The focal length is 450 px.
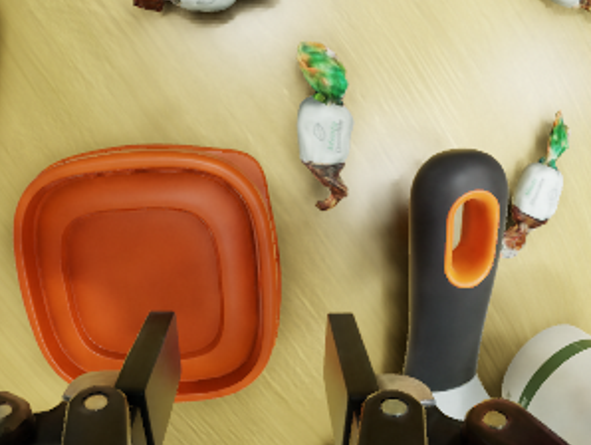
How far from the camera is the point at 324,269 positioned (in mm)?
189

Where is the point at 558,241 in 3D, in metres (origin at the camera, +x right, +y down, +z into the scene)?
(0.129, 0.008, 0.196)

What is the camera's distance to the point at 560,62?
17.4cm

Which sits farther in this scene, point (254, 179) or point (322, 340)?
point (322, 340)

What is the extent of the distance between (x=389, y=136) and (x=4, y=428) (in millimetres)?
161

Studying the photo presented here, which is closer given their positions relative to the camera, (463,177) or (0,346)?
(463,177)

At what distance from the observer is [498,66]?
0.172 meters

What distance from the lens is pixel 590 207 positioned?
19.3 centimetres

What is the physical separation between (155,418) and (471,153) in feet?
0.406

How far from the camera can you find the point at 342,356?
0.319ft

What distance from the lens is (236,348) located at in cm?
18.6

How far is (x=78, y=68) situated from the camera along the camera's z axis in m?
0.158

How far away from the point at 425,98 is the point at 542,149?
2.48 inches

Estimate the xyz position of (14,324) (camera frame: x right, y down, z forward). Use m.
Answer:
(-0.135, 0.049, 0.184)

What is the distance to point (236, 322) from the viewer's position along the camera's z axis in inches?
7.18

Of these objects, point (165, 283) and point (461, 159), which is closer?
point (461, 159)

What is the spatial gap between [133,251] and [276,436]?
4.64 inches
